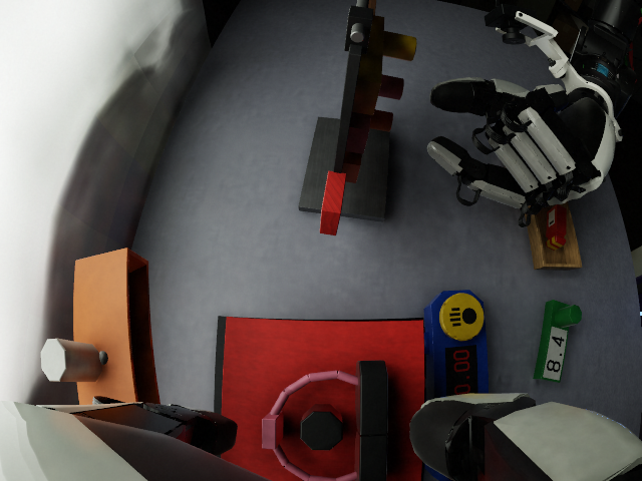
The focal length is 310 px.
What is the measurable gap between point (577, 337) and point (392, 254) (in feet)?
0.719

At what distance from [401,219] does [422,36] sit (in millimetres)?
329

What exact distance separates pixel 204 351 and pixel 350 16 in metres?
0.256

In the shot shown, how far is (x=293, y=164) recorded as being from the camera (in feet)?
1.011

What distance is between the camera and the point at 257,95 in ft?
1.143

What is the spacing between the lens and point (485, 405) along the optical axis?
0.079 m

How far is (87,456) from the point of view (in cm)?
1.7

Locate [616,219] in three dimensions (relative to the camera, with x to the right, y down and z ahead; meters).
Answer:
(0.385, -0.027, 0.279)

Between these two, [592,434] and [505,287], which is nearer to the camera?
[592,434]

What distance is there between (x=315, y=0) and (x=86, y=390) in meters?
0.609

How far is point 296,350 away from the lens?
14.8 centimetres

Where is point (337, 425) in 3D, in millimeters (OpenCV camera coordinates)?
(7, 77, 115)

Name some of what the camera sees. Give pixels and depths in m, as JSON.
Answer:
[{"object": "green block", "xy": [556, 333], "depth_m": 0.225}]

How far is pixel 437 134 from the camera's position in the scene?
321mm

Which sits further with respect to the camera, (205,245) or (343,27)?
(343,27)

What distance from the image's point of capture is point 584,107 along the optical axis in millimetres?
166

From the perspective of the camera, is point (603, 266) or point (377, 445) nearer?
point (377, 445)

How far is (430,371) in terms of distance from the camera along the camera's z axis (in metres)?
0.222
